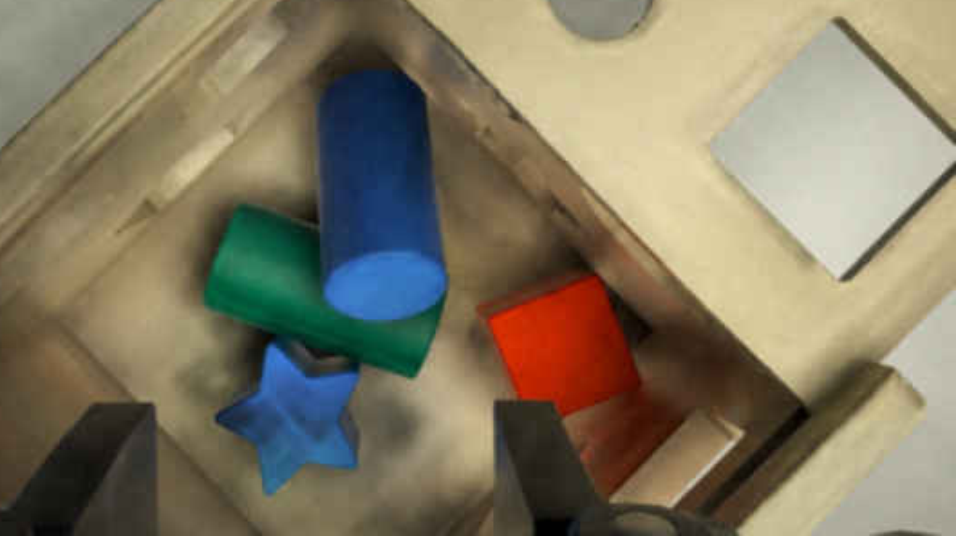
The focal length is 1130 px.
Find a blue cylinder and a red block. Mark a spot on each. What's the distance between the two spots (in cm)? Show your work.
Blue cylinder: at (380, 221), depth ~ 27.0 cm
Red block: at (532, 340), depth ~ 28.2 cm
Offset across the image ~ 4.8 cm
Depth offset = 28.2 - 27.0 = 1.2 cm
Distance = sqrt(offset across the image**2 + depth offset**2) = sqrt(4.8**2 + 1.2**2) = 4.9 cm
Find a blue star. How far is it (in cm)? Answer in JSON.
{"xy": [286, 406], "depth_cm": 28.1}
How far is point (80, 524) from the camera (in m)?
0.099
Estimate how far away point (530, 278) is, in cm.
32.2
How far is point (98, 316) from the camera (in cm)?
32.1
